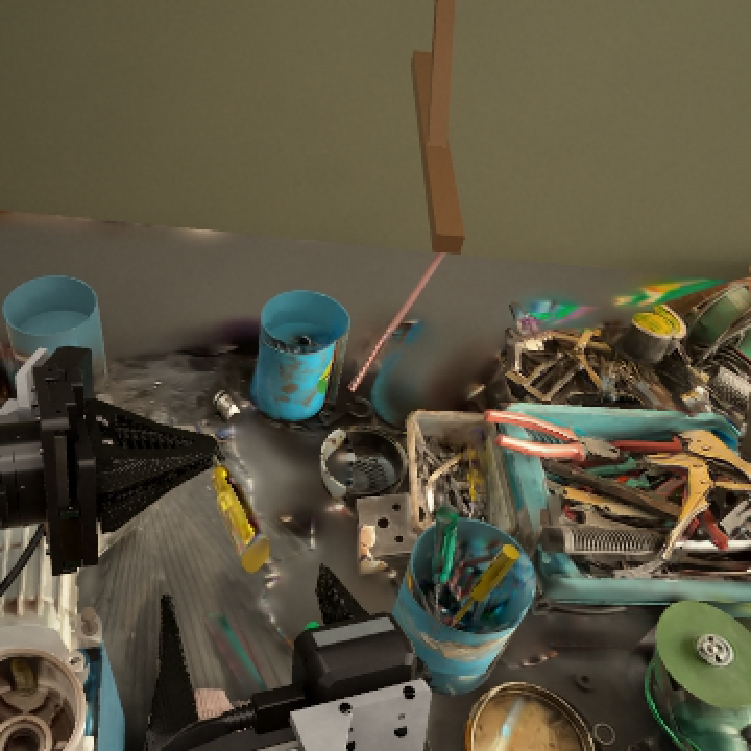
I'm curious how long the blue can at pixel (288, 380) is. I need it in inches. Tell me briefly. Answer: The real-world length of the blue can at pixel (288, 380) comes to approximately 6.2 in.
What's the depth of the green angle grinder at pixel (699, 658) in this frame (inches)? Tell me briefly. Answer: The green angle grinder at pixel (699, 658) has a depth from the camera of 26.8 in.
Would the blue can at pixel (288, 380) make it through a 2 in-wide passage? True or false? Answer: false
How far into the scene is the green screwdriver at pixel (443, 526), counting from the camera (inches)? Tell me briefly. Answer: The z-distance from the camera to the green screwdriver at pixel (443, 526) is 26.6 in.
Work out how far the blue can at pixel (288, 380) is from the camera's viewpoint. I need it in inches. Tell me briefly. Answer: The blue can at pixel (288, 380) has a depth from the camera of 35.6 in.
